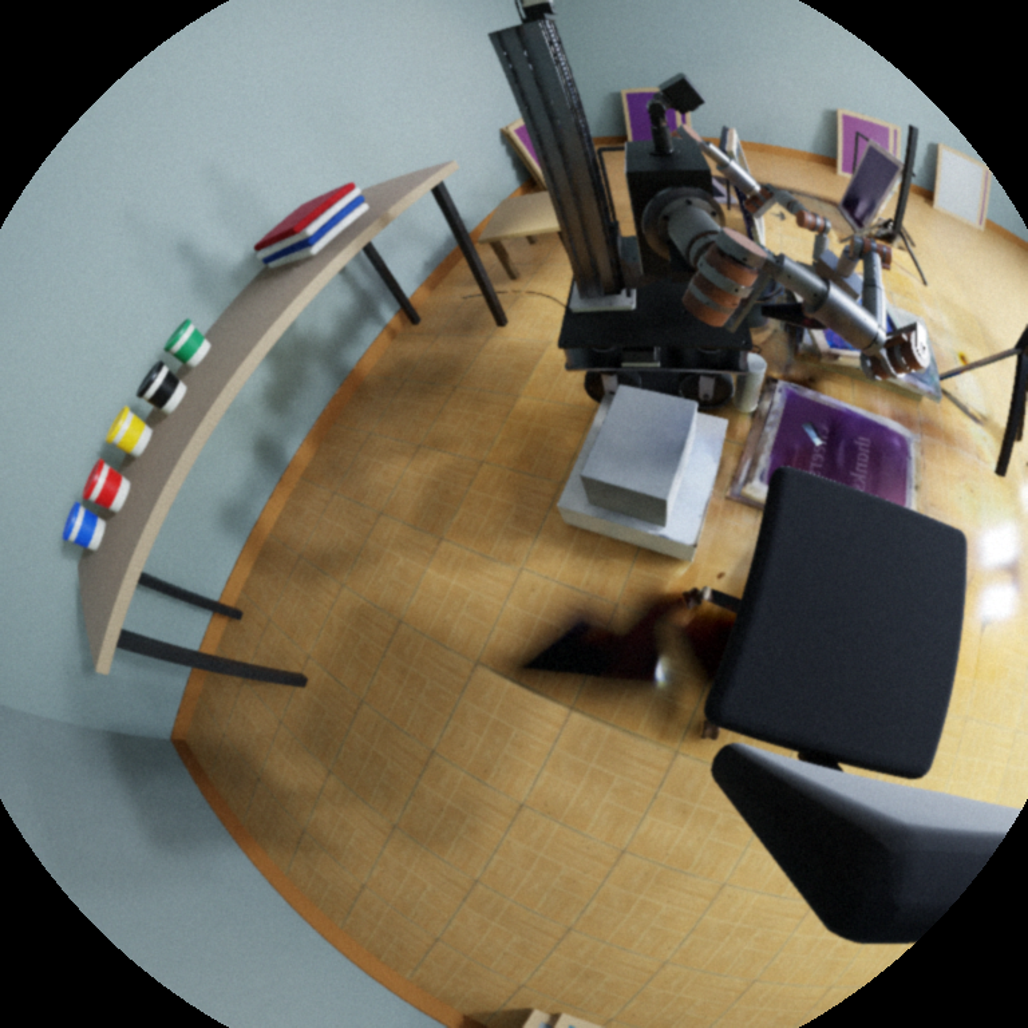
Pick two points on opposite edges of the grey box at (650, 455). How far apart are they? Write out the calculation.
Actual size ~ 23.5 cm
Endpoints: (595, 438), (685, 466)
Size in pixels = sqrt((685 - 595)**2 + (466 - 438)**2) = 94 px
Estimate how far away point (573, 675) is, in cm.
103.0
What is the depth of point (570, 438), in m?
1.35
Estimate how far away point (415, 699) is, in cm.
113.2
